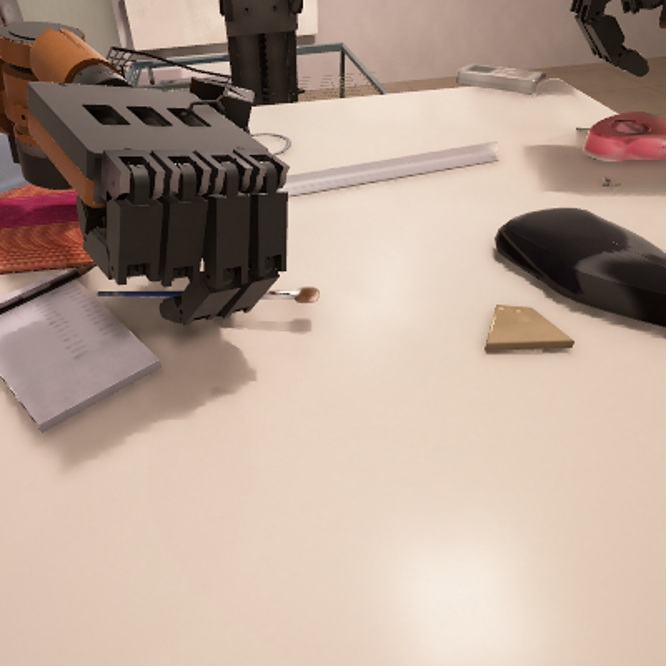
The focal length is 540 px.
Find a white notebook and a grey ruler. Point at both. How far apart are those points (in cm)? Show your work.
White notebook: pixel (75, 343), depth: about 43.4 cm
Grey ruler: pixel (482, 155), depth: about 65.6 cm
Difference in the image plane: about 47.3 cm
Depth difference = 65.6 - 43.4 = 22.2 cm
Total distance = sqrt(difference in the image plane^2 + depth difference^2) = sqrt(47.3^2 + 22.2^2) = 52.3 cm
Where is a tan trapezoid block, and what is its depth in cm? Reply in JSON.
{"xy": [518, 335], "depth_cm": 40.6}
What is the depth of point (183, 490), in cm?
33.3
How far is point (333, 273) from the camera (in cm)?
50.1
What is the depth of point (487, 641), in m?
0.26
